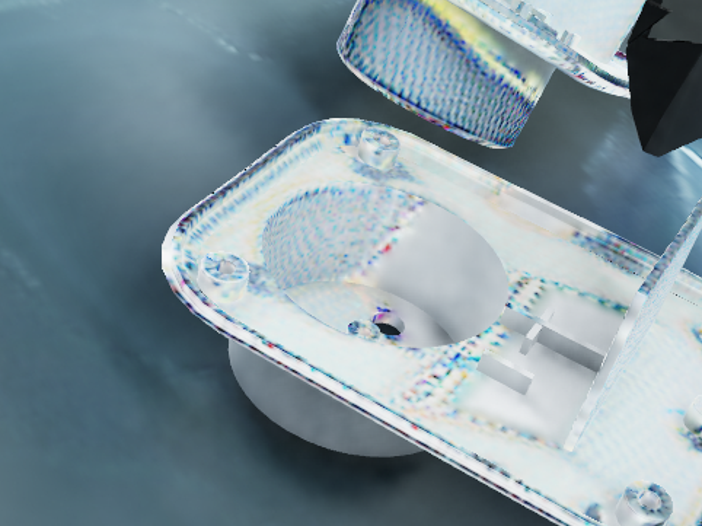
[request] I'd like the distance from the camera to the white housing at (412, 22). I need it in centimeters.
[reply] About 21.9 centimetres
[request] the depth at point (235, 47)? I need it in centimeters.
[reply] About 25.0 centimetres
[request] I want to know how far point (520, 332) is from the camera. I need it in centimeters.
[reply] About 16.8 centimetres
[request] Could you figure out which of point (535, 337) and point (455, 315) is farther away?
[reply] Point (455, 315)
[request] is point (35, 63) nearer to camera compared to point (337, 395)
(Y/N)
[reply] N
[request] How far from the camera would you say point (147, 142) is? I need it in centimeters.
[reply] About 22.1 centimetres
